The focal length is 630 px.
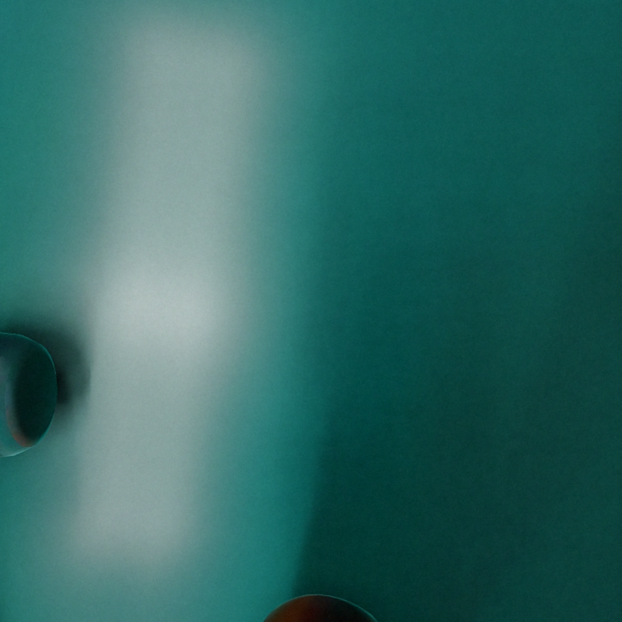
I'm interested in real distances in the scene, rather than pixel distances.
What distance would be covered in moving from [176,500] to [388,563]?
5.0cm

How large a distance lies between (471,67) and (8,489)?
0.134 metres

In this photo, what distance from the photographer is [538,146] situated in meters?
0.121

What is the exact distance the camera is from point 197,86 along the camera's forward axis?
0.399 ft

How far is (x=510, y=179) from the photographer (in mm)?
122

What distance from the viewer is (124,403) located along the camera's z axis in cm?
13.6

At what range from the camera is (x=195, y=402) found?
13.5 cm

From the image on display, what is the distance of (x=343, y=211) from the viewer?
4.93 inches

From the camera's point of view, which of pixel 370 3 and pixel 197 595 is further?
pixel 197 595

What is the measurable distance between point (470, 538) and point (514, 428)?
2.7cm

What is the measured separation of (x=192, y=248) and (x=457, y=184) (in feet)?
0.180

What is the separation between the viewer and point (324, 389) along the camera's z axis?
13.3 centimetres

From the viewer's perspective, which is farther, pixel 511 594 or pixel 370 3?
pixel 511 594

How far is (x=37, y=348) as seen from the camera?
123mm

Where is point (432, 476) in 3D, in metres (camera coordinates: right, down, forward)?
(0.027, 0.036, 0.136)

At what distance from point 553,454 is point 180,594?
0.296 ft

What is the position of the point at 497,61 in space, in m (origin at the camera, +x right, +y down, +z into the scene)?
(0.035, -0.047, 0.118)

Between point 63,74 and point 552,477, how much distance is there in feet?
0.428

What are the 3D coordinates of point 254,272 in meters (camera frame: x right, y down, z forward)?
(-0.012, -0.008, 0.129)

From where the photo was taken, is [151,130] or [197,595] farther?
[197,595]

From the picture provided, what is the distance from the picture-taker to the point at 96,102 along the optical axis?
0.123 meters
